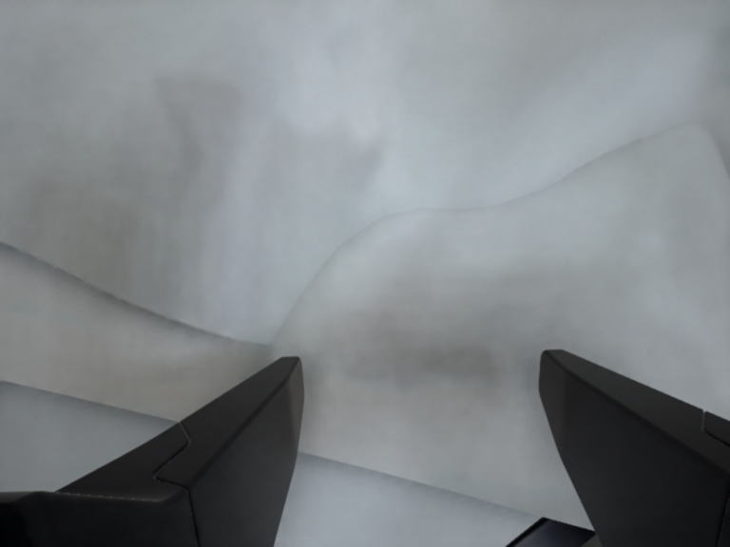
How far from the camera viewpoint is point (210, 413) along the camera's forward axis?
0.256 feet

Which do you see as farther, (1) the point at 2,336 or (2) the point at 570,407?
(1) the point at 2,336

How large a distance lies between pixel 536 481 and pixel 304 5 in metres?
0.13

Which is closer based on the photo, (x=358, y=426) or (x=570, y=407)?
(x=570, y=407)

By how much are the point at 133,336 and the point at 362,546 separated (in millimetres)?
77

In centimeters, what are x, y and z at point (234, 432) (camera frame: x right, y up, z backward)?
(-1.8, -2.2, -7.1)

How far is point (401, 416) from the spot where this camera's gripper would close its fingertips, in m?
0.02

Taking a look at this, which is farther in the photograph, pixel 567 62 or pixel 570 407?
pixel 567 62

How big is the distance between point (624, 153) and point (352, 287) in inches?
3.04

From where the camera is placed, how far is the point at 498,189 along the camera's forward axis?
0.13m

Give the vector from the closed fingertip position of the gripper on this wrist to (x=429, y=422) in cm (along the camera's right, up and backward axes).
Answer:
(0.3, -1.3, -1.1)

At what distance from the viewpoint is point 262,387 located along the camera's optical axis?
8.8 centimetres

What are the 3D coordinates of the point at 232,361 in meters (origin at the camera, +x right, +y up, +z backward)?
(-0.033, -0.022, -0.125)

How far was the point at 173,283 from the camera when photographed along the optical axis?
11.8 centimetres

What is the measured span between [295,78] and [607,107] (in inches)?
3.02

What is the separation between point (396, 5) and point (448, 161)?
0.136 feet

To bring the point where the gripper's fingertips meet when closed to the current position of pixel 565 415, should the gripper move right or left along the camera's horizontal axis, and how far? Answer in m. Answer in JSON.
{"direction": "right", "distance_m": 0.025}

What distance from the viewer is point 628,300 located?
12.4cm

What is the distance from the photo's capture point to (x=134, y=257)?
118 millimetres

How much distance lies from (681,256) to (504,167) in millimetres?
49

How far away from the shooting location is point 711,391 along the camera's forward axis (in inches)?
4.80

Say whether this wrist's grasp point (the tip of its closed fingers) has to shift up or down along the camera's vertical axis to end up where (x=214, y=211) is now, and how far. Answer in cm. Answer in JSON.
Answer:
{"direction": "up", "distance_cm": 3.7}

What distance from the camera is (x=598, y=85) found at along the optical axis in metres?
0.12

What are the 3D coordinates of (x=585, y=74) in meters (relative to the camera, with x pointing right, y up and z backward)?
(0.053, 0.048, -0.122)

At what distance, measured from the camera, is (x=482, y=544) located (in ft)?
0.40
